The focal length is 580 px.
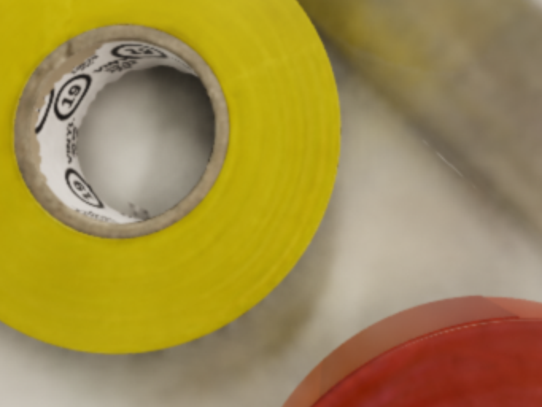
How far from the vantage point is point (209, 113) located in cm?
12.0

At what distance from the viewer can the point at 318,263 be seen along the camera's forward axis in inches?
4.66

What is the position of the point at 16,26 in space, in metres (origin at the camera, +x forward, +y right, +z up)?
(0.103, -0.043, 0.032)

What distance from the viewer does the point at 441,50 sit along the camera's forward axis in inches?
3.73

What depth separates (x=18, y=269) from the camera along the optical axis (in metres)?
0.104

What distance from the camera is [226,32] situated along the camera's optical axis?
100 mm

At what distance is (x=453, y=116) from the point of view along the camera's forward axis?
105 millimetres

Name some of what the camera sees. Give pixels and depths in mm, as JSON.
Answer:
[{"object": "yellow tape", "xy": [0, 85], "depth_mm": 104}]

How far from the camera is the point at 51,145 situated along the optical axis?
0.366 ft

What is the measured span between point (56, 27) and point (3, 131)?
0.020m

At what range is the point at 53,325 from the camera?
103 millimetres

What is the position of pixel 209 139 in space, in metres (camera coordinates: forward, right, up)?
(0.120, -0.012, 0.014)
